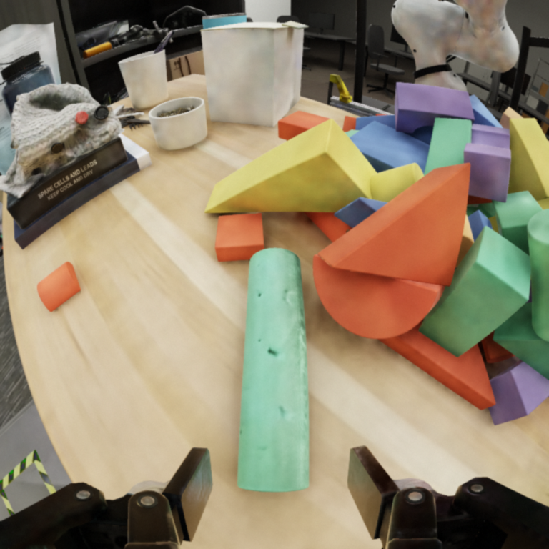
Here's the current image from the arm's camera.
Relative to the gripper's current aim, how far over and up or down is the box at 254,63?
0.030 m to the left, 0.393 m up

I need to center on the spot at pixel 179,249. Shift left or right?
left

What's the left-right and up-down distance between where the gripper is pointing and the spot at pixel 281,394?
0.001 m to the right, 0.023 m up

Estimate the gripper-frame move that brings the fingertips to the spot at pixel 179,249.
0.088 m to the left, 0.121 m up, 0.124 m forward

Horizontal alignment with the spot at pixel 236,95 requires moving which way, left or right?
left

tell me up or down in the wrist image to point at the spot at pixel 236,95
up

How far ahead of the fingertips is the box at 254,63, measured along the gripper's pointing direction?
0.153 m

